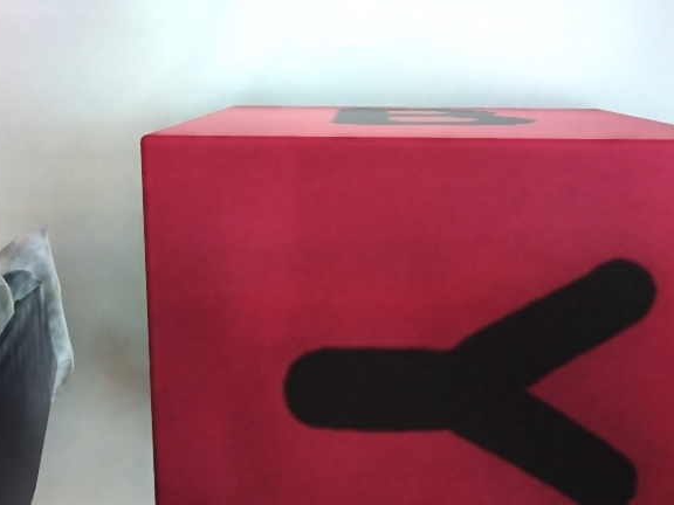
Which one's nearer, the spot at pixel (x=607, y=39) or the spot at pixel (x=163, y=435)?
spot at pixel (x=163, y=435)

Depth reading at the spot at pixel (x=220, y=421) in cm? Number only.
8.0

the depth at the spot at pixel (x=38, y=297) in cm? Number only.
8.9

